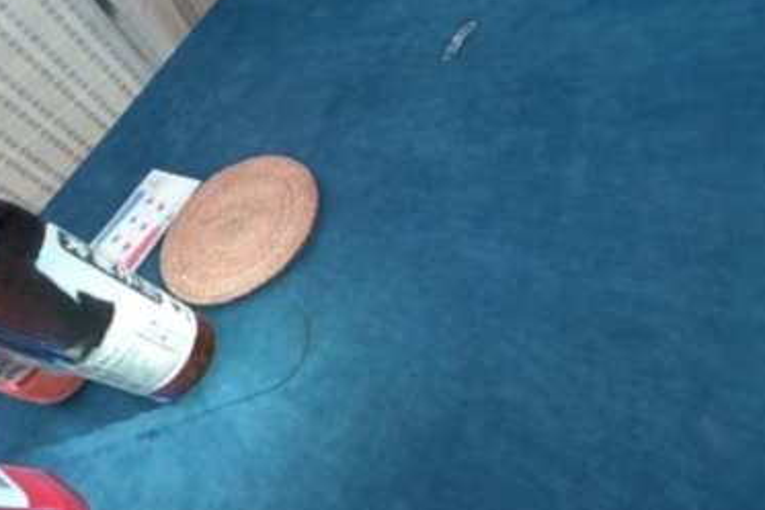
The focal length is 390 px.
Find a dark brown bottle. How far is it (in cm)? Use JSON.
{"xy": [19, 279], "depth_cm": 16.8}
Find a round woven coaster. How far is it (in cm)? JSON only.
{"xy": [243, 216], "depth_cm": 33.2}
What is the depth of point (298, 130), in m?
0.376
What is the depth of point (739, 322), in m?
0.174
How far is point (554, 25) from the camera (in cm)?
31.2
